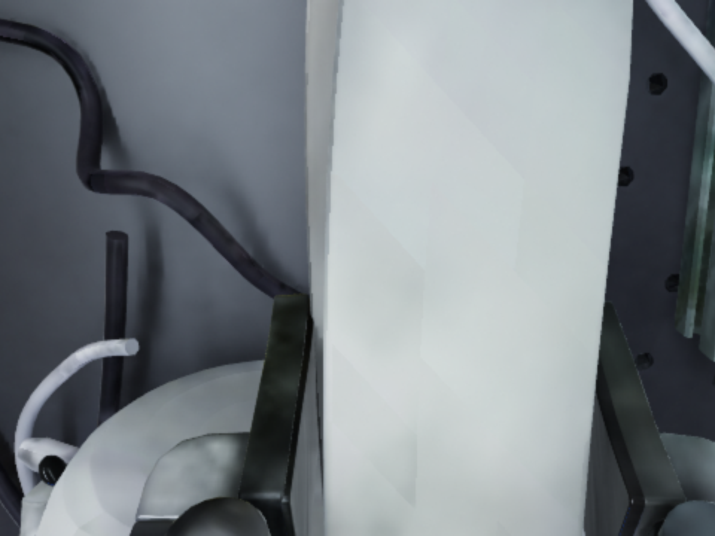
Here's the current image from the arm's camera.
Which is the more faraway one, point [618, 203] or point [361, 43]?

point [618, 203]

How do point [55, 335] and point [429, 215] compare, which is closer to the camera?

point [429, 215]

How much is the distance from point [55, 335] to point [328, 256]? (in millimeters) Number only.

160

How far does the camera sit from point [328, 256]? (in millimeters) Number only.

81

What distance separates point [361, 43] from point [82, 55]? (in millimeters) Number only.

138

